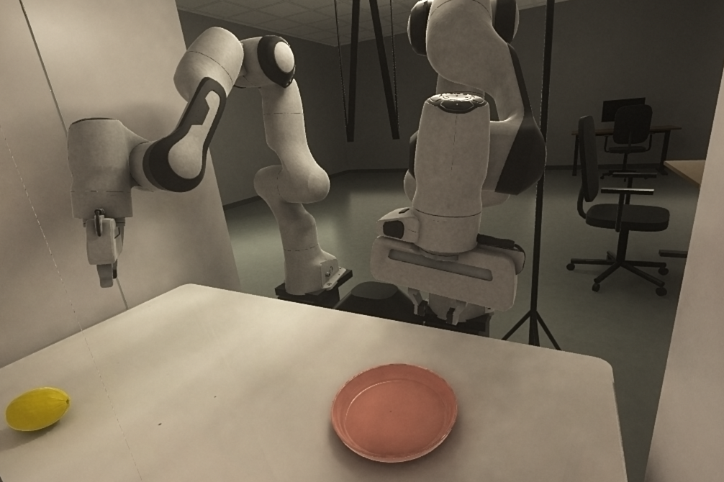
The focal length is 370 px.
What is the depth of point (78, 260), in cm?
91.1
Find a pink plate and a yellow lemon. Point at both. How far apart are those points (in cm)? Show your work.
Pink plate: at (405, 430), depth: about 54.5 cm
Yellow lemon: at (32, 410), depth: about 58.7 cm
Gap across the image: about 59.7 cm
Depth gap = 58.7 - 54.5 = 4.2 cm
Straight-line distance = sqrt(gap across the image^2 + depth gap^2) = sqrt(59.7^2 + 4.2^2) = 59.8 cm
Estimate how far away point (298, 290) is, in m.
1.13
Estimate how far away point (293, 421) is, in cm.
58.5
